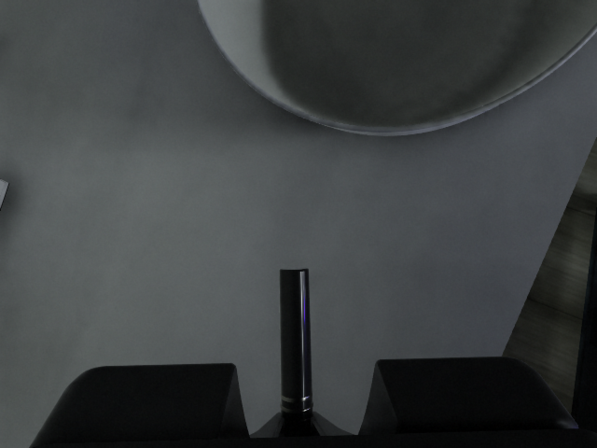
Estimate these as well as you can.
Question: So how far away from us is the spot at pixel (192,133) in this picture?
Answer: 9.7 inches.

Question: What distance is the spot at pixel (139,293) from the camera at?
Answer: 10.0 inches.

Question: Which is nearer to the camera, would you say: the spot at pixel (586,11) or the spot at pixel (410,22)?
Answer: The spot at pixel (586,11).

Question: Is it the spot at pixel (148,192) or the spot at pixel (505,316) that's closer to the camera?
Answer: The spot at pixel (505,316).

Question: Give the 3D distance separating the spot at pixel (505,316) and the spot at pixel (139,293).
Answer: 8.1 inches.

